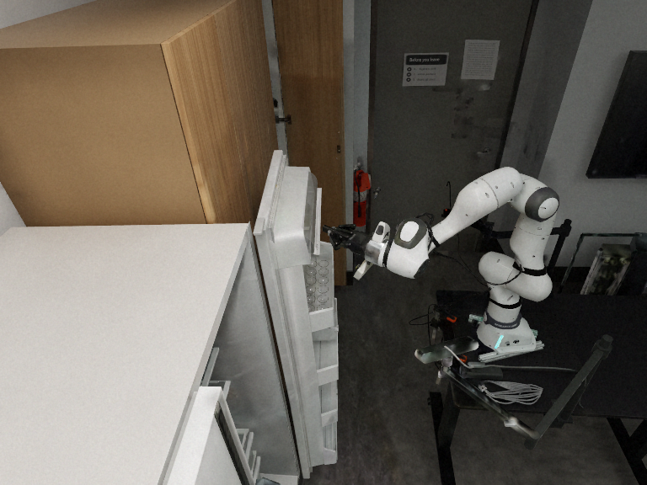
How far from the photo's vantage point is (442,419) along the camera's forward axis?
2160mm

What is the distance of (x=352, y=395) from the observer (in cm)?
262.2

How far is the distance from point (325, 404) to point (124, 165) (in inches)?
55.53

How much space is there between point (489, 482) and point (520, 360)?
97.6cm

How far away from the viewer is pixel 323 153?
8.711 feet

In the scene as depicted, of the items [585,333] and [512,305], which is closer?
[512,305]

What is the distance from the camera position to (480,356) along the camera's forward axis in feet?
5.33

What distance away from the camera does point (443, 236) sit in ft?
4.37

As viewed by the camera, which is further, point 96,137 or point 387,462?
point 387,462

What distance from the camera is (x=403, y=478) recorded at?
7.277ft

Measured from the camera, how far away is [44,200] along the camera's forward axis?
1232mm

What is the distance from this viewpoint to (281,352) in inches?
58.70

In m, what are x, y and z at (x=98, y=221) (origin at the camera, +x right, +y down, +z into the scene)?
(-0.688, -0.063, 1.267)

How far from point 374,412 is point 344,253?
1.14m

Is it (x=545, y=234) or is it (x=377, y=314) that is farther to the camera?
(x=377, y=314)

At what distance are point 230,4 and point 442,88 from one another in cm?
186.8

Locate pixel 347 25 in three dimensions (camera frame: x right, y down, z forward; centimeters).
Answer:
(13.0, -117.9, 225.6)
